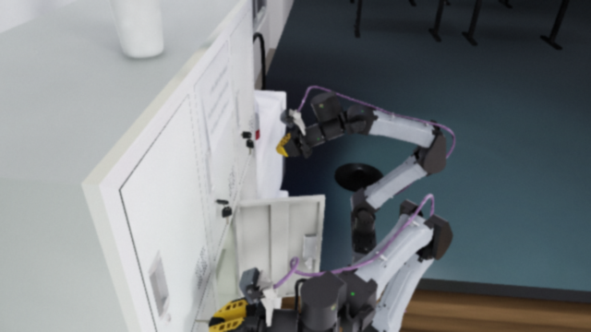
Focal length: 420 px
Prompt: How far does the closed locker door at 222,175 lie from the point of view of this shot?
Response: 961 mm.

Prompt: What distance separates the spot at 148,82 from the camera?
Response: 638 mm.

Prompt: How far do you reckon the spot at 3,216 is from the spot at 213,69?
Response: 464 mm.

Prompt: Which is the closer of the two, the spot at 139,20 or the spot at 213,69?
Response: The spot at 139,20.

